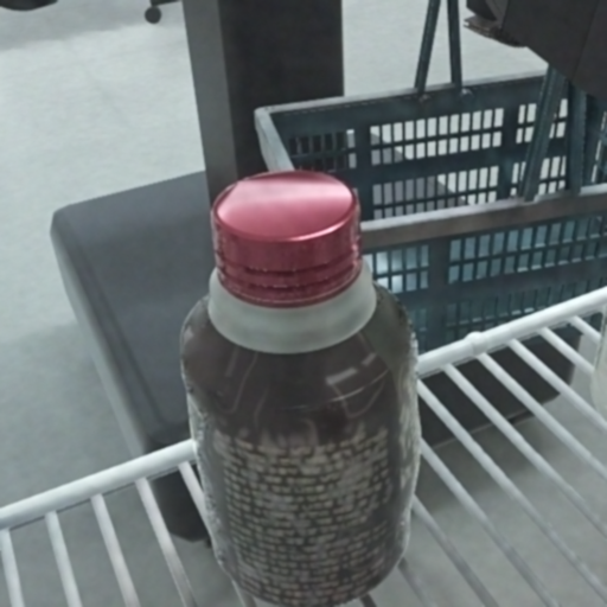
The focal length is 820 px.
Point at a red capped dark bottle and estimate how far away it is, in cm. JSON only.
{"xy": [269, 408], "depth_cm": 20.0}
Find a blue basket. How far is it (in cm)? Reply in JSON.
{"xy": [562, 235], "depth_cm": 52.6}
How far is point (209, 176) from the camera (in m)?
1.125
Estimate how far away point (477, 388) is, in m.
0.987
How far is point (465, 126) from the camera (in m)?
1.977
